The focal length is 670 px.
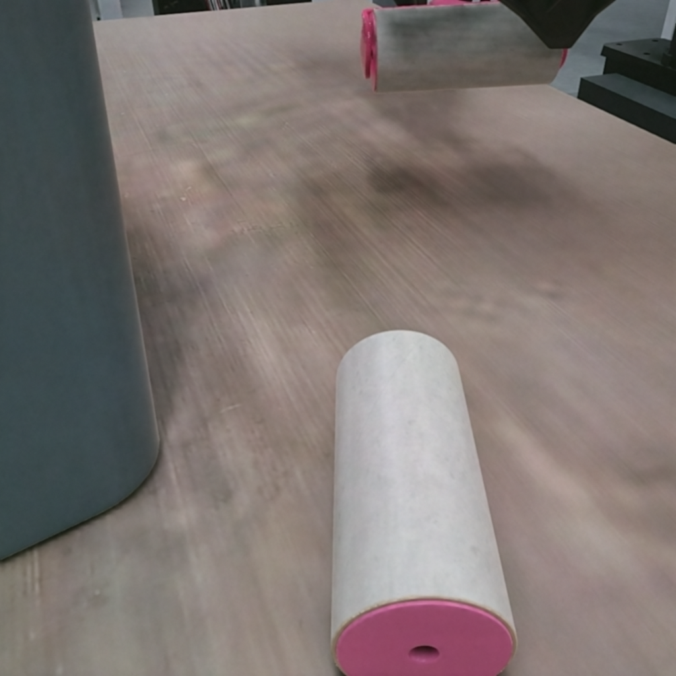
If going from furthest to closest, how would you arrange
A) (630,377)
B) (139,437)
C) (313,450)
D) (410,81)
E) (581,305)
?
(410,81) → (581,305) → (630,377) → (313,450) → (139,437)

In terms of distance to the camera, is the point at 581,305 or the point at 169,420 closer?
the point at 169,420

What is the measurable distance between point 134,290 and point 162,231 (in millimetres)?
192

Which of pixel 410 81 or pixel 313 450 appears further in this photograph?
pixel 410 81

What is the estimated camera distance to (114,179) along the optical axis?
6.84 inches

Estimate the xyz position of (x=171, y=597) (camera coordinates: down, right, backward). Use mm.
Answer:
(74, -48, -191)

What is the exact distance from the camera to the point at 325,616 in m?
0.185

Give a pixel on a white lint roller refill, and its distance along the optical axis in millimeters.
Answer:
(427, 613), 143 millimeters

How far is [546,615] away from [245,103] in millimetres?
497

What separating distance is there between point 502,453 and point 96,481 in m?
0.135

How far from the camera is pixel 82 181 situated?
0.158 meters

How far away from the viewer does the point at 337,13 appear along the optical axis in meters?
0.882

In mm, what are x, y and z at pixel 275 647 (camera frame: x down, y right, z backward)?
(83, -17, -178)

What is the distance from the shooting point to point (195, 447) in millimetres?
239

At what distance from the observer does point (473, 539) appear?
158mm

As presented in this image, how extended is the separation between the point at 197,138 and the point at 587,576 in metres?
0.421

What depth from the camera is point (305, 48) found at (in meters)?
0.728

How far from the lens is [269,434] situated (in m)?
0.243
